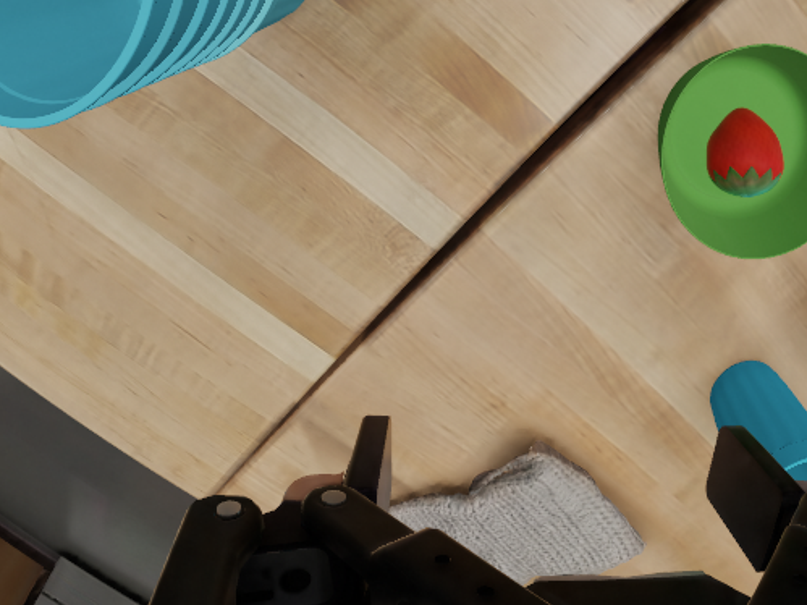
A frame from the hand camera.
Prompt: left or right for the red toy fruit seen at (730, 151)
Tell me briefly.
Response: Easy: right.

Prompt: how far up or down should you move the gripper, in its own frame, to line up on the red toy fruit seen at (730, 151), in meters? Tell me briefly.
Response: You'd move 0.081 m up.

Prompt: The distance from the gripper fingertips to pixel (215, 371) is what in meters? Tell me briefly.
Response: About 0.326 m from pixel (215, 371).

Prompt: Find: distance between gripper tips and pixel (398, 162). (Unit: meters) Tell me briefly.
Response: Roughly 0.229 m.

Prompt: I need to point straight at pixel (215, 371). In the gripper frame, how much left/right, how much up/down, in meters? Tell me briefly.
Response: It's 0.192 m left and 0.078 m down.

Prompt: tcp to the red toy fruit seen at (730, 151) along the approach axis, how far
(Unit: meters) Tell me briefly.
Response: Estimated 0.164 m.

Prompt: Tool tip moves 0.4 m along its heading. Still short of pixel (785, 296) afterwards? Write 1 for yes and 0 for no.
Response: 0

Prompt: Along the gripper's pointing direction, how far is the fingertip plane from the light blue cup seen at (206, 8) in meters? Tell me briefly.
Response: Approx. 0.012 m.

